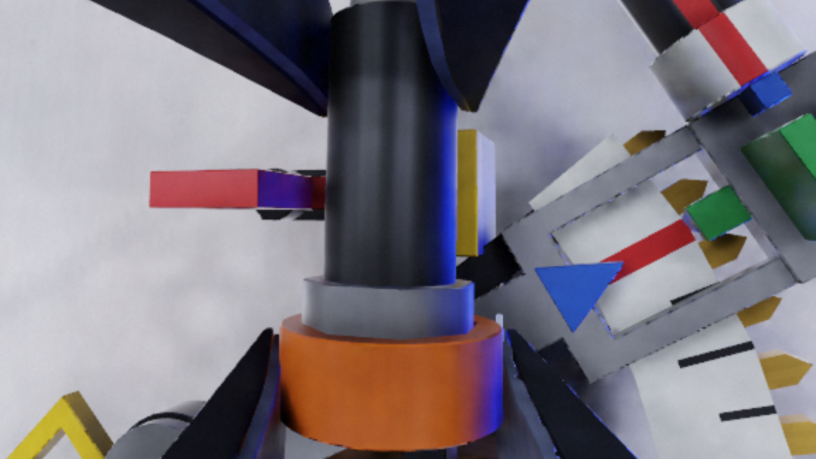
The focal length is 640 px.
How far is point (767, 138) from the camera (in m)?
0.08
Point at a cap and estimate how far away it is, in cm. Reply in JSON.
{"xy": [346, 393], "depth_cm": 8.1}
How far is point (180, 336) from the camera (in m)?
0.18
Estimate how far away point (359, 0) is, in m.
0.10
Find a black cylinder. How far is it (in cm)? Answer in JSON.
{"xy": [383, 152], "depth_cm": 8.9}
